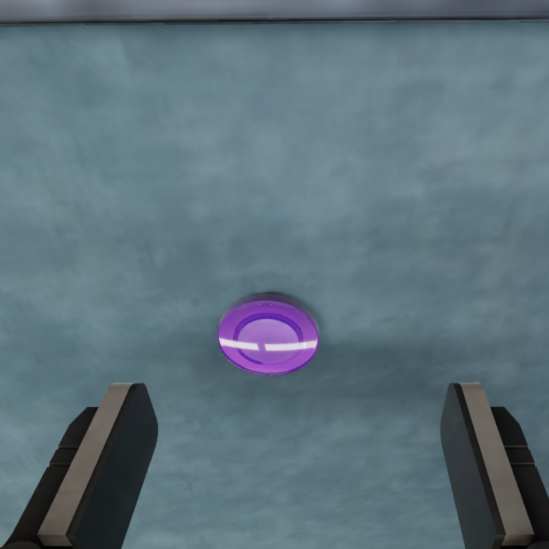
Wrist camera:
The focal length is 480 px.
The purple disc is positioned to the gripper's left.
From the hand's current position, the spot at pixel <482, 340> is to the right.
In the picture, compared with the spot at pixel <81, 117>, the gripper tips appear lower.
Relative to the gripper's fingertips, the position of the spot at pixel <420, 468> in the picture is lower.
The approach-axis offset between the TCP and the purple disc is 2.3 centimetres.
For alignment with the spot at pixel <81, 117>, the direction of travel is left.
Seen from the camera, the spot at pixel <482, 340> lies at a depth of 15.3 centimetres.
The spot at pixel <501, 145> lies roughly 8.0 centimetres from the fingertips.
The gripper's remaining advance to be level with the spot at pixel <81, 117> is 2.8 centimetres.
